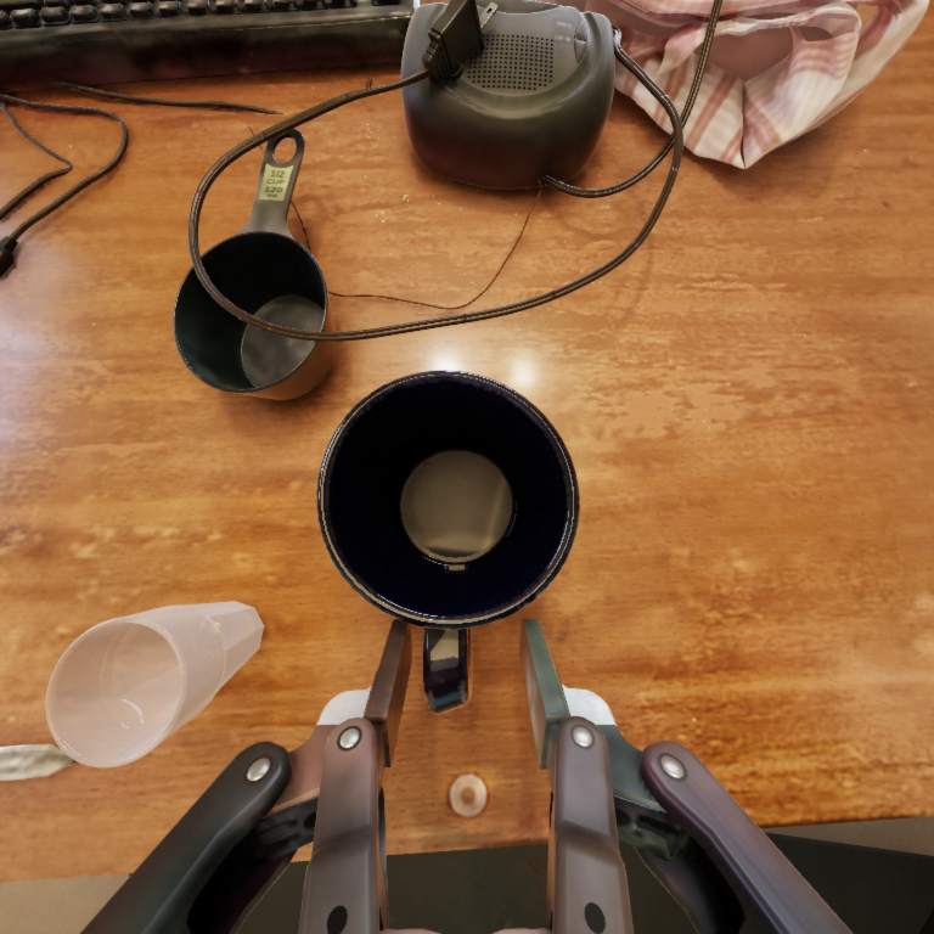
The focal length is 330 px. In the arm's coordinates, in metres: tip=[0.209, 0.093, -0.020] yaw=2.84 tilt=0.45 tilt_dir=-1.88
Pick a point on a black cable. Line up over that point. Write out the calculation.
Black cable: pixel (455, 28)
Spot straight below the gripper: (465, 606)
Error right in the image ≈ -0.008 m
Error up in the image ≈ 0.300 m
Image right, in the arm's axes = (cos(yaw), sin(yaw)) = (cos(2.84), sin(2.84)) = (-0.955, 0.297)
Image up, in the arm's axes = (-sin(yaw), cos(yaw)) = (-0.297, -0.955)
Move = error right · image right + error up · image up = -0.008 · (-0.955, 0.297) + 0.300 · (-0.297, -0.955) = (-0.081, -0.289) m
Goal = tip + move = (0.209, 0.093) + (-0.081, -0.289) = (0.128, -0.196) m
Distance to move = √((-0.081)² + (-0.289)²) = 0.300 m
Lined up before the move (within 0.02 m)? 0.300 ≥ 0.02, so no
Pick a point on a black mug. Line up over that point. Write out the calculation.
Black mug: pixel (422, 461)
Spot straight below the gripper: (465, 606)
Error right in the image ≈ -0.027 m
Error up in the image ≈ 0.079 m
Image right, in the arm's axes = (cos(yaw), sin(yaw)) = (cos(2.84), sin(2.84)) = (-0.955, 0.297)
Image up, in the arm's axes = (-sin(yaw), cos(yaw)) = (-0.297, -0.955)
Move = error right · image right + error up · image up = -0.027 · (-0.955, 0.297) + 0.079 · (-0.297, -0.955) = (0.002, -0.083) m
Goal = tip + move = (0.209, 0.093) + (0.002, -0.083) = (0.211, 0.010) m
Distance to move = √(0.002² + (-0.083)²) = 0.083 m
Lined up before the move (within 0.02 m)? 0.083 ≥ 0.02, so no
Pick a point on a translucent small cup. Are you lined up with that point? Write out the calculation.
Translucent small cup: pixel (139, 670)
Spot straight below the gripper: (465, 606)
Error right in the image ≈ -0.149 m
Error up in the image ≈ -0.024 m
Image right, in the arm's axes = (cos(yaw), sin(yaw)) = (cos(2.84), sin(2.84)) = (-0.955, 0.297)
Image up, in the arm's axes = (-sin(yaw), cos(yaw)) = (-0.297, -0.955)
Move = error right · image right + error up · image up = -0.149 · (-0.955, 0.297) + (-0.024) · (-0.297, -0.955) = (0.149, -0.021) m
Goal = tip + move = (0.209, 0.093) + (0.149, -0.021) = (0.358, 0.072) m
Distance to move = √(0.149² + (-0.021)²) = 0.150 m
Lined up (within 0.02 m)? 0.150 ≥ 0.02, so no
